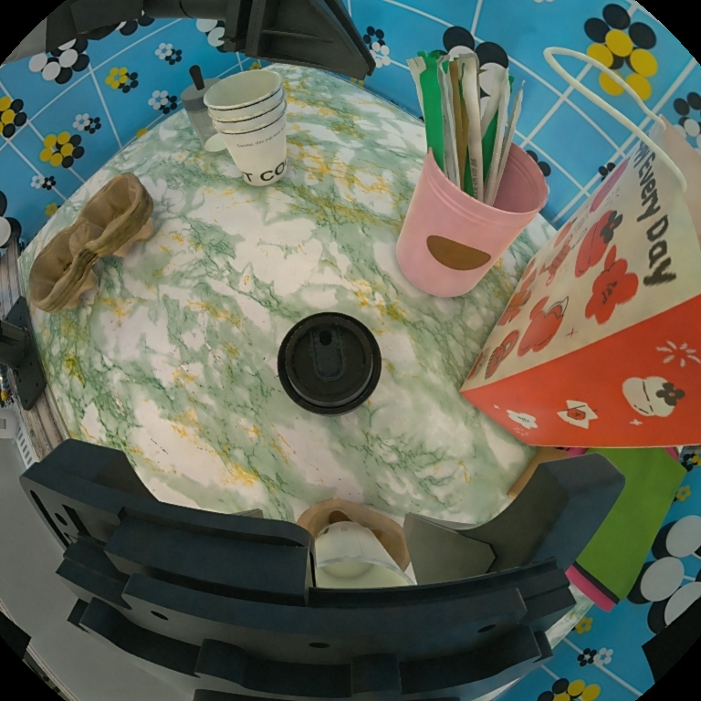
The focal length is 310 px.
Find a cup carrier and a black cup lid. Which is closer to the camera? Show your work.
Cup carrier: at (102, 222), depth ~ 31.1 cm
Black cup lid: at (316, 368), depth ~ 24.8 cm
Depths: 24.8 < 31.1
Closer: black cup lid
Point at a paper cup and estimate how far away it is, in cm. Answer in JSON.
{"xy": [253, 95], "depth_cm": 27.5}
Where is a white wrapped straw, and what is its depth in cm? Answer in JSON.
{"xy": [490, 185], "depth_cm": 23.3}
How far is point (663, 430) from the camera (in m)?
0.118
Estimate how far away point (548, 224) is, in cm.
37.0
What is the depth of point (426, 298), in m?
0.334
